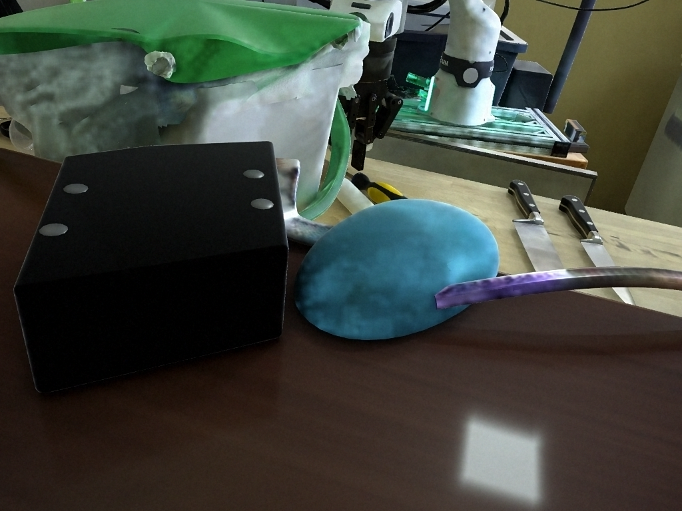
Operator: To grasp the black case located at (x=92, y=266), what opening width is needed? A rough figure will do.
Robot: About 8 cm.
Operator: From this vantage point, how far off is the knife located at (x=597, y=256)? A rough figure will do.
Robot: About 62 cm from the camera.
